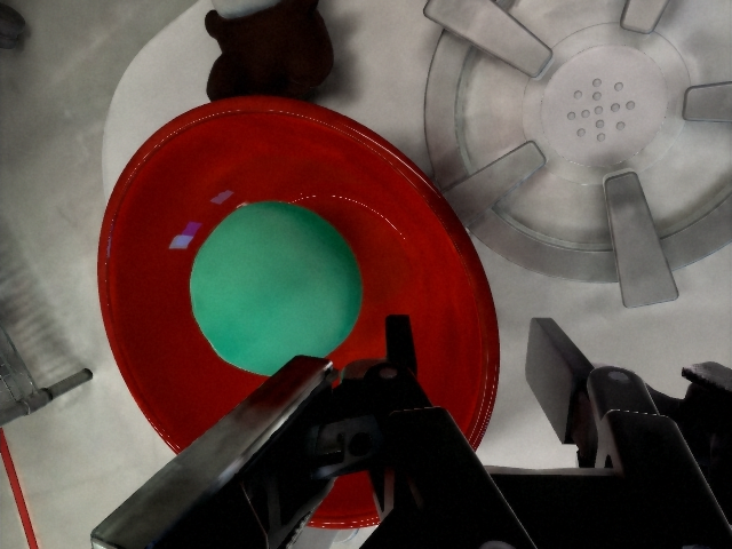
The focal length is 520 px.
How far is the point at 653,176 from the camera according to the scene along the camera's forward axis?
18.5 cm

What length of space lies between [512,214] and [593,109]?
1.94 inches

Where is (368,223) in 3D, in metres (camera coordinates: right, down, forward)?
(0.001, -0.021, 0.211)

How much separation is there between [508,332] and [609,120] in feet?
0.315

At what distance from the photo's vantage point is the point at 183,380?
0.229m

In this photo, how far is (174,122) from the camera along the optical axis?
0.172 m

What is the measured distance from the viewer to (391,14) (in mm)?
213

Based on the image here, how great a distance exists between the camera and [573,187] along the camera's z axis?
195 millimetres

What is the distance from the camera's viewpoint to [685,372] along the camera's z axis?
11.5 centimetres

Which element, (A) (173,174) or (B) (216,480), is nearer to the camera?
(B) (216,480)

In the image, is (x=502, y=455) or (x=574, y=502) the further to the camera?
(x=502, y=455)

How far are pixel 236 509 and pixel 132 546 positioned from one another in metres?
0.015

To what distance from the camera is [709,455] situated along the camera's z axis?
4.34 inches

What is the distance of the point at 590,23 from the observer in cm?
17.9

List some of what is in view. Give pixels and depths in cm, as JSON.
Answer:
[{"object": "green round toy", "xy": [241, 286], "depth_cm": 17.2}]

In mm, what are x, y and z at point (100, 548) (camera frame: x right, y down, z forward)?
(-35, 36, 68)

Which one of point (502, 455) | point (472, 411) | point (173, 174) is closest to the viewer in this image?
point (472, 411)

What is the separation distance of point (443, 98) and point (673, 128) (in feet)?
0.267
